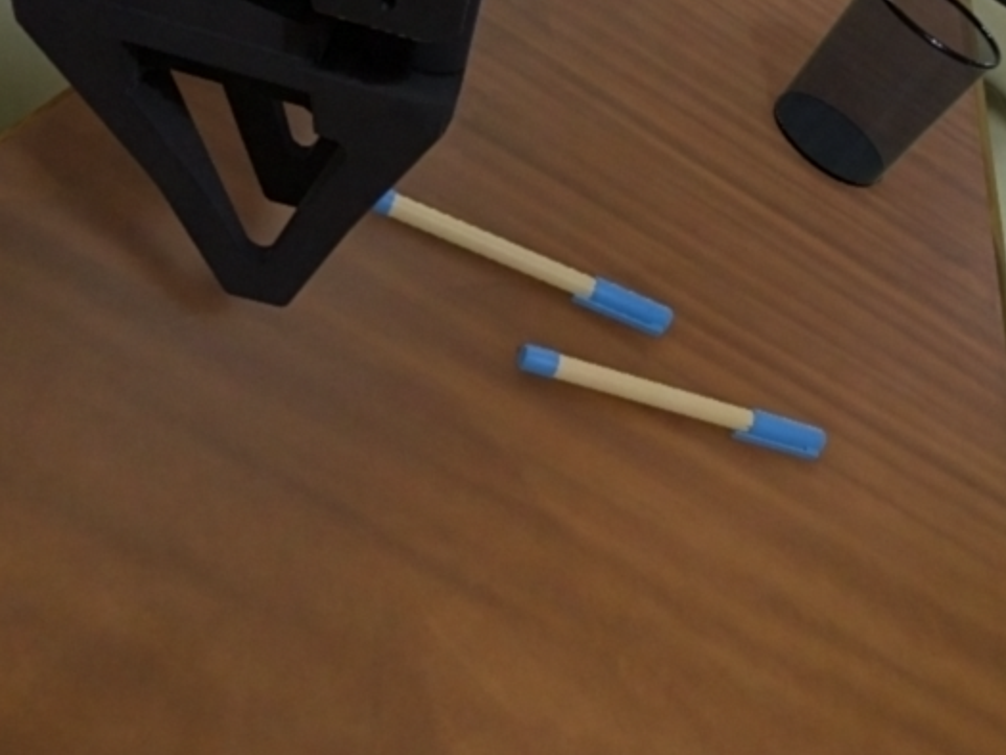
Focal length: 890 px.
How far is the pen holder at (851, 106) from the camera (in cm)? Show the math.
Physical size ≈ 8.2 cm
Edge pixels: (829, 27), (930, 128)
Size in pixels = √((930 - 829)² + (128 - 27)²) = 143 px
Depth = focal length · physical size / size in pixels = 890 · 8.2 / 143 = 51.0 cm
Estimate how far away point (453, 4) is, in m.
0.112
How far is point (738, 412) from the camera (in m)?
0.365
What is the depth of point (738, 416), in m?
0.365
